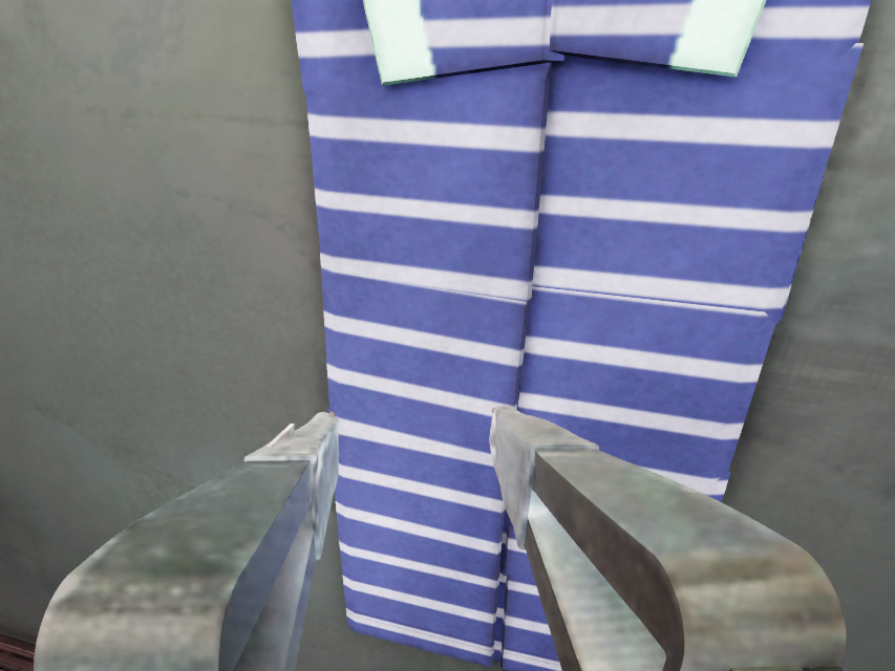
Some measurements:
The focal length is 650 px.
[request] Could you tell me the side and height adjustment to line the gripper up with the point at column 452, row 575? Measure in inches.
[reply] right: 1 inch, down: 7 inches
[request] Do we move right or left to line up with the point at column 90, row 178?
[reply] left
[request] State the gripper-frame displacement from the fingertips to the point at column 398, row 207. Measure in inches.
[reply] left: 0 inches, up: 1 inch, forward: 4 inches
[request] What's the z-distance of the point at column 452, row 575 from the camera? Measure in inches.
[reply] 12 inches
